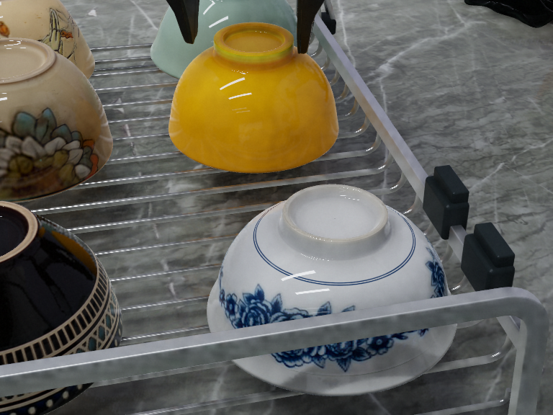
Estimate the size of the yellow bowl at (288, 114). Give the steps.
Actual span ≈ 10.1 cm
Edge pixels: (172, 97), (333, 97)
Span in the image = 333 - 172 = 161 px
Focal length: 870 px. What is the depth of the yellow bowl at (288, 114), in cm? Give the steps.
Distance from the camera = focal length × actual span / span in the image = 870 × 10.1 / 161 = 54.6 cm
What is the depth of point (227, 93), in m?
0.52
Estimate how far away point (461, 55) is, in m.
0.78
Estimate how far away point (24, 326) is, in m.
0.35
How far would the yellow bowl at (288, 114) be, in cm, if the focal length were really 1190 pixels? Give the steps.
Distance from the camera = focal length × actual span / span in the image = 1190 × 10.1 / 161 = 74.7 cm
